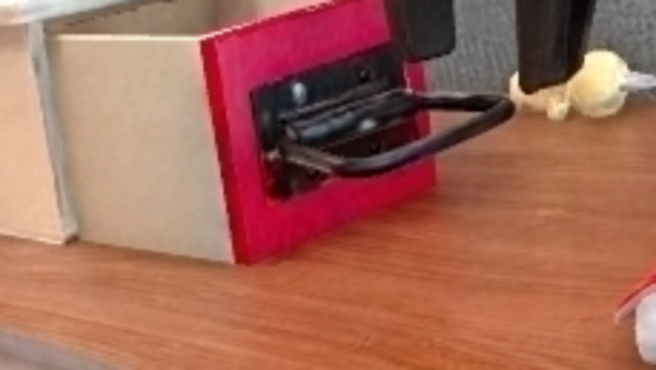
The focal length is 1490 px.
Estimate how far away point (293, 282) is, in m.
0.540
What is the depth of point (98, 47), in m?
0.585
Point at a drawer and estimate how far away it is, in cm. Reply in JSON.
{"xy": [296, 116], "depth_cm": 56.9}
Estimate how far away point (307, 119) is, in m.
0.573
